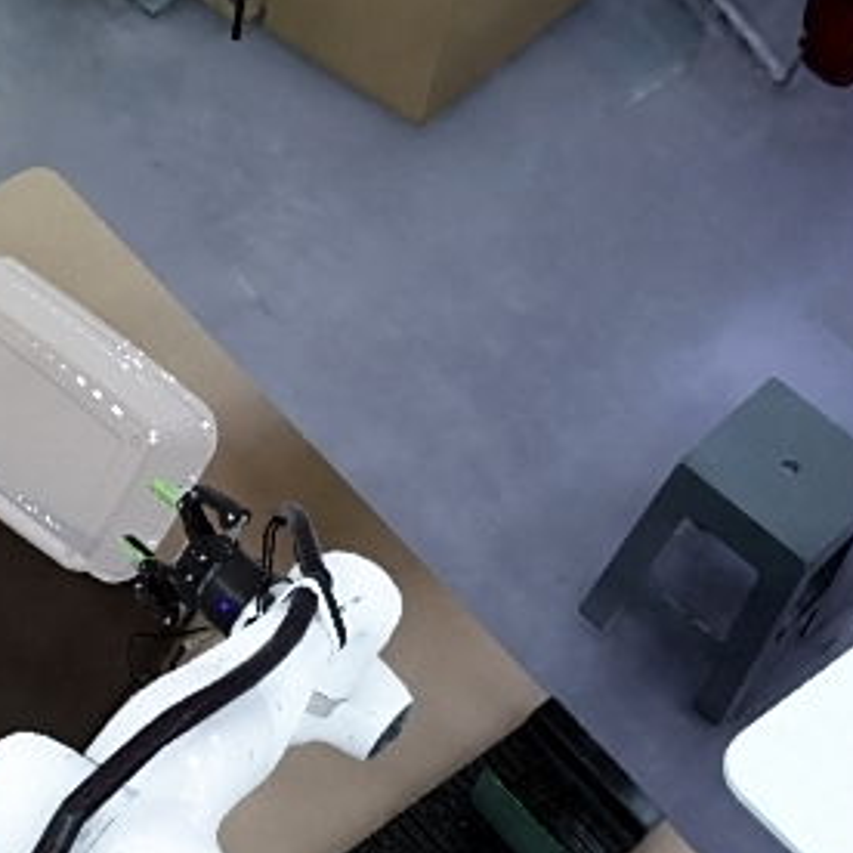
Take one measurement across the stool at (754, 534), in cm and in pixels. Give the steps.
Actual size ≈ 41.5 cm
Edges: (677, 633), (839, 426)
Size in pixels = sqrt((839 - 677)^2 + (633 - 426)^2) = 263 px
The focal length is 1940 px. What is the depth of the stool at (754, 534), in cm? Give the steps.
Distance = focal length * actual size / size in pixels = 1940 * 41.5 / 263 = 306.1 cm
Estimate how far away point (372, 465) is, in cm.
339.7
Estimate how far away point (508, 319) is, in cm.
360.9
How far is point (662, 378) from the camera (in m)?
3.60
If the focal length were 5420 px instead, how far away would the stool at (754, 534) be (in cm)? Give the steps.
Distance = focal length * actual size / size in pixels = 5420 * 41.5 / 263 = 855.2 cm
